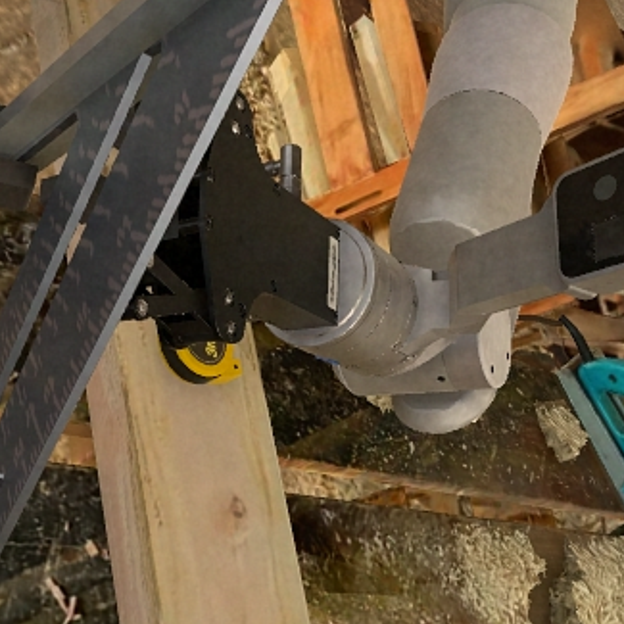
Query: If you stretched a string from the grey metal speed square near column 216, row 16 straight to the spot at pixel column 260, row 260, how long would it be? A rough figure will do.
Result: 13 cm.
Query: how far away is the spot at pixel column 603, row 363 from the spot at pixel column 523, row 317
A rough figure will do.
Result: 11 cm.
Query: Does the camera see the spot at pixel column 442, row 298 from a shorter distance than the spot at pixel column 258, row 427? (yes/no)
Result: Yes.
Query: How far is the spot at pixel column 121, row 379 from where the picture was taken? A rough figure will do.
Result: 54 cm.
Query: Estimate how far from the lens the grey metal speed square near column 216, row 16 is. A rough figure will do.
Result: 18 cm.
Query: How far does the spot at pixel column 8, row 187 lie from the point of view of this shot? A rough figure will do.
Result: 24 cm.
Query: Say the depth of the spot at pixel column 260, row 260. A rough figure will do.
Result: 30 cm.
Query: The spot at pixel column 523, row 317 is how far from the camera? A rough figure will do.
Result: 114 cm.
